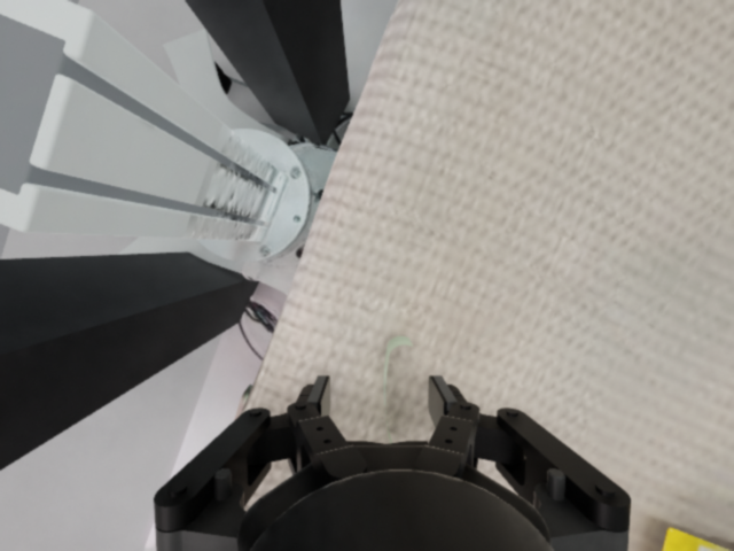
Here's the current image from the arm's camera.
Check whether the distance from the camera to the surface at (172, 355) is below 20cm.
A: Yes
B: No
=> B
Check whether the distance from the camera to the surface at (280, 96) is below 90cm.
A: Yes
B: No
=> A
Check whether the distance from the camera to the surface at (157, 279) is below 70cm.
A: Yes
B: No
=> A
